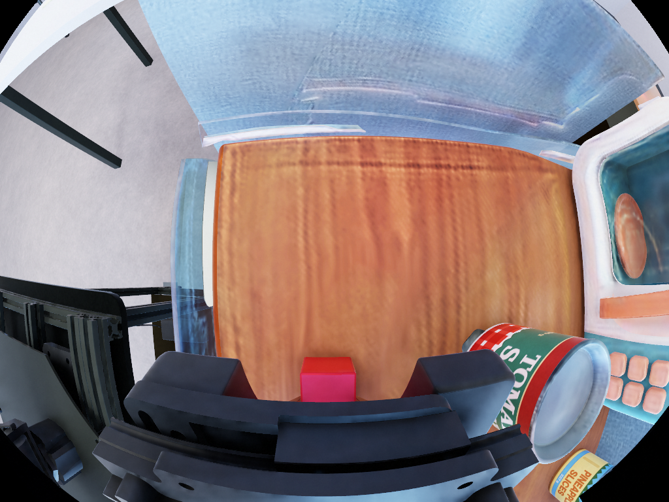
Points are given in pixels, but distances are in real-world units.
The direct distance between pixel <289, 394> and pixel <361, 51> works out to 325 millimetres.
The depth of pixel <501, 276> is 163 millimetres.
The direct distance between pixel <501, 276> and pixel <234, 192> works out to 192 millimetres.
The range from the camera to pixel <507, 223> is 167 millimetres.
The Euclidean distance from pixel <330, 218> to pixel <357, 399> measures 106 millimetres.
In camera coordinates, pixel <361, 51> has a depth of 235 millimetres.
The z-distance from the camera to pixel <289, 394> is 152 millimetres.
